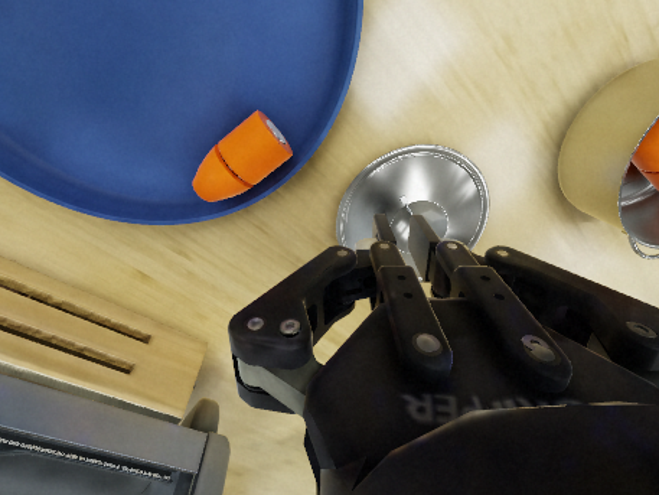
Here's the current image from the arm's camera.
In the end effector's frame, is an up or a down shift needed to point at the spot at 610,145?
up

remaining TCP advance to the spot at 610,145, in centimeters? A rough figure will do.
3

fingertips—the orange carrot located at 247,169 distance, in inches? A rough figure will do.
4

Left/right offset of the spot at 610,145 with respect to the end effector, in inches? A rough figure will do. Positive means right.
5

